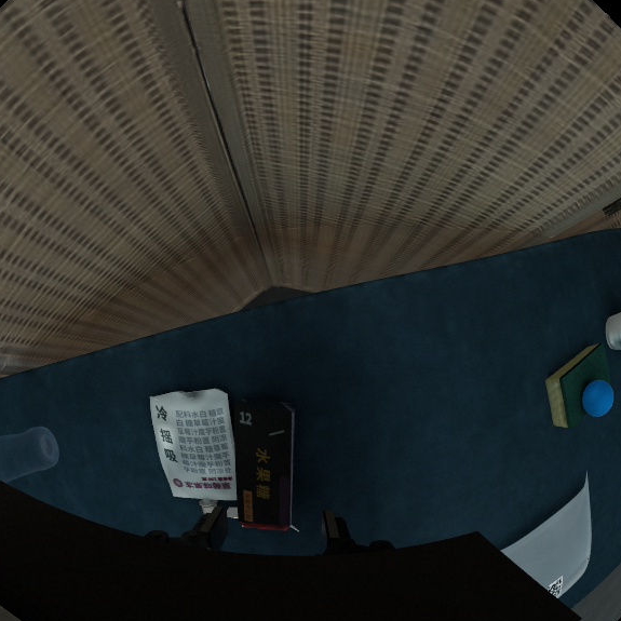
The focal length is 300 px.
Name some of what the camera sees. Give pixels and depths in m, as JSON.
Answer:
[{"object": "white spout pouch", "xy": [186, 429], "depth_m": 0.247}, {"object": "clear bottle", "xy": [34, 451], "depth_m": 0.209}, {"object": "blue ball", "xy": [597, 405], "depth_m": 0.221}]

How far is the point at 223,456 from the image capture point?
24.8 cm

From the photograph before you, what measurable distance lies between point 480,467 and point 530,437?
8.1 cm

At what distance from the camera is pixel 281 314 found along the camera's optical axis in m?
0.291

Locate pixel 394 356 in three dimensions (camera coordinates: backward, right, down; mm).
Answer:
(-287, 84, 45)

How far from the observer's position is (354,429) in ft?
0.896

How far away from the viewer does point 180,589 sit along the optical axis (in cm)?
2.2

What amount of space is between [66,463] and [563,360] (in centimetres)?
64.9

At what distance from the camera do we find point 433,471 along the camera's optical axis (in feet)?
0.873

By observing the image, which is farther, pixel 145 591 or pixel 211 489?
pixel 211 489

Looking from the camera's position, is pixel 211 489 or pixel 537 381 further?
pixel 537 381

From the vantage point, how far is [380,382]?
282 millimetres

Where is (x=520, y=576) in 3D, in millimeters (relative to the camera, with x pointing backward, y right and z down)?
(-20, 26, 32)

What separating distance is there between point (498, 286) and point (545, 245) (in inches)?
4.79

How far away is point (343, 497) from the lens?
26.0 centimetres

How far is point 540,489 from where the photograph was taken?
26.0 centimetres

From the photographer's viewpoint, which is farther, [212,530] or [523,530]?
[523,530]

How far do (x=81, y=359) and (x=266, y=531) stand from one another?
0.284 meters
